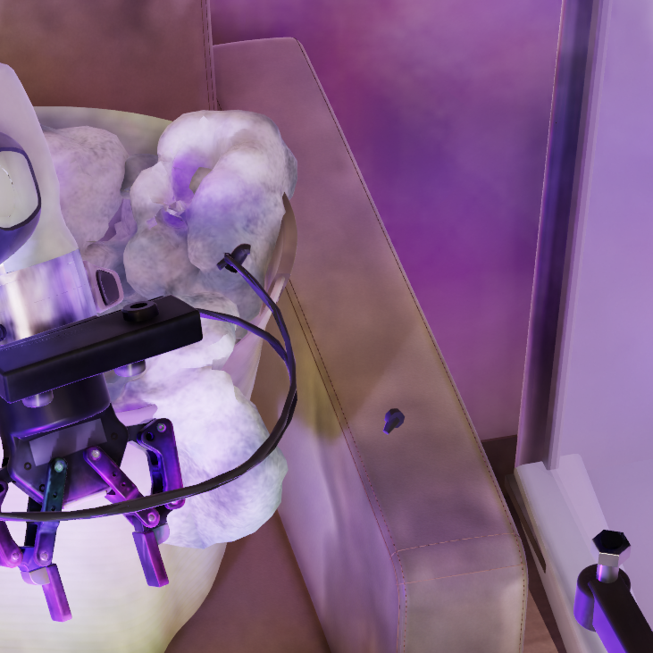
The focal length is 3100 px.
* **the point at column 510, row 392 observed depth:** 3.24 meters
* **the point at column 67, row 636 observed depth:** 2.37 meters
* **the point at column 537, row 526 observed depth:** 3.23 meters
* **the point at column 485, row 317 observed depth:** 3.16 meters
